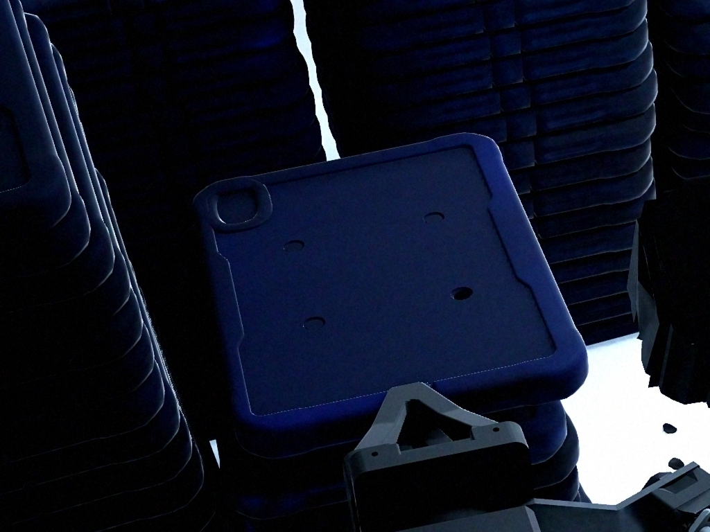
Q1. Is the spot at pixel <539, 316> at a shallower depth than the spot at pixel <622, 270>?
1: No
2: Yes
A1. 2

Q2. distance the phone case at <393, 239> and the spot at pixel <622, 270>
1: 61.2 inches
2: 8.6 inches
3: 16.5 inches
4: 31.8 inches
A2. 2

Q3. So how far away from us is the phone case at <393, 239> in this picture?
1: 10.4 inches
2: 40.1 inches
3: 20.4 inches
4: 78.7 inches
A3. 2

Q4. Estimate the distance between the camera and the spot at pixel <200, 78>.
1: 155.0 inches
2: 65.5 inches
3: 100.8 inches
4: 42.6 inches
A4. 4

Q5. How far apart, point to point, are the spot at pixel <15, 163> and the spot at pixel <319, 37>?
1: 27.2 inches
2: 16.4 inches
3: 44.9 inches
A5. 2

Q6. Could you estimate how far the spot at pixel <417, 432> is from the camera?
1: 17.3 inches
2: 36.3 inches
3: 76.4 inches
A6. 2

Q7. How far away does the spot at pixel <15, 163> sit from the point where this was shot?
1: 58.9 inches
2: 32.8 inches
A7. 2

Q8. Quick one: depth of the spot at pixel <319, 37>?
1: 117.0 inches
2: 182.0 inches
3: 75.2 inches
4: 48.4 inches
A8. 4

